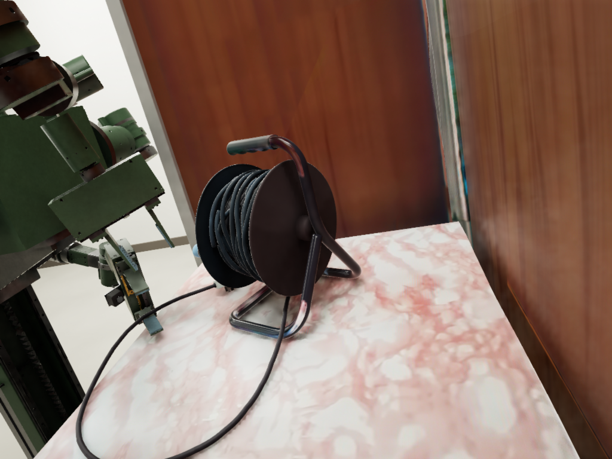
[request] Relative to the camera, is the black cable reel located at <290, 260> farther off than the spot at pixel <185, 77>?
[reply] no
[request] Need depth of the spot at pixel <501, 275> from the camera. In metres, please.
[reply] 0.776 m
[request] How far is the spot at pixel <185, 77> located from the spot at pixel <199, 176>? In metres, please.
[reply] 0.249 m
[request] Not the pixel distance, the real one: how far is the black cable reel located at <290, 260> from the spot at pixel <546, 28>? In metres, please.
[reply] 0.459 m
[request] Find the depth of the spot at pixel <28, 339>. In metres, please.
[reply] 0.972 m
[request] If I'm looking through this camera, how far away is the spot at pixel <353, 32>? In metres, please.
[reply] 0.955 m
